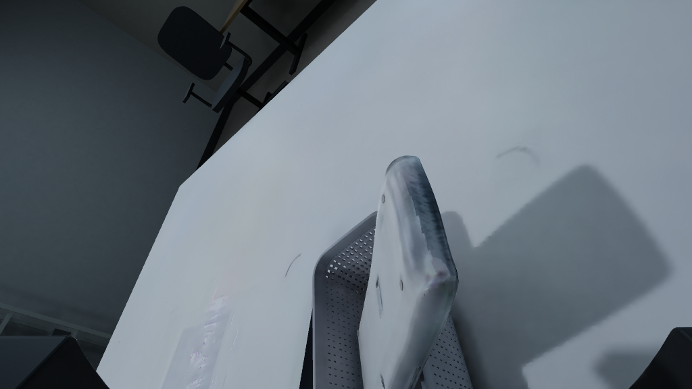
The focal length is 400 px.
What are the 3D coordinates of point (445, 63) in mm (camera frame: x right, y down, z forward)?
(116, -153, 471)

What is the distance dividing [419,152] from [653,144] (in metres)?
0.210

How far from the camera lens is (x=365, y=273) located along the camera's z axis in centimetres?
37.0

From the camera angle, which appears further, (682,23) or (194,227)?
(194,227)

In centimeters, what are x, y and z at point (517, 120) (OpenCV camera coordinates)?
(14.5, -6.3, 34.2)

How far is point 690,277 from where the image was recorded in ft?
0.665

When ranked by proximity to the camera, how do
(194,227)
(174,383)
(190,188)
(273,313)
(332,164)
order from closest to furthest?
(273,313) < (332,164) < (174,383) < (194,227) < (190,188)

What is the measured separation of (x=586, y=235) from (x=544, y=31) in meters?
0.213

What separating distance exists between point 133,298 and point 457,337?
1.035 meters

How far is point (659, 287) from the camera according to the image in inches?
8.29

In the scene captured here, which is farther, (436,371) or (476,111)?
(476,111)

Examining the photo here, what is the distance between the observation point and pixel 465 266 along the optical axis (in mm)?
310

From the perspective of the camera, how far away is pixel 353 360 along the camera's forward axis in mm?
318

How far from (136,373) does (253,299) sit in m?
0.401

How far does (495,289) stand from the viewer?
0.925ft

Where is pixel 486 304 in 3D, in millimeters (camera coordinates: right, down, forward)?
(98, 76, 281)

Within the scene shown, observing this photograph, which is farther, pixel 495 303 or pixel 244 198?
pixel 244 198

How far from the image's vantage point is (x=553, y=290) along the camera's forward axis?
25.1cm

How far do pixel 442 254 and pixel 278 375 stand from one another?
12.74 inches

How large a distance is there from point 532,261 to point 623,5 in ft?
0.715

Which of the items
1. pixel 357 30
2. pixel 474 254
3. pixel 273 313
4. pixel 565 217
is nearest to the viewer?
pixel 565 217

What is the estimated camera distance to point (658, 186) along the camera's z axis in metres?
0.234

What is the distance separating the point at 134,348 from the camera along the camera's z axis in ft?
2.799
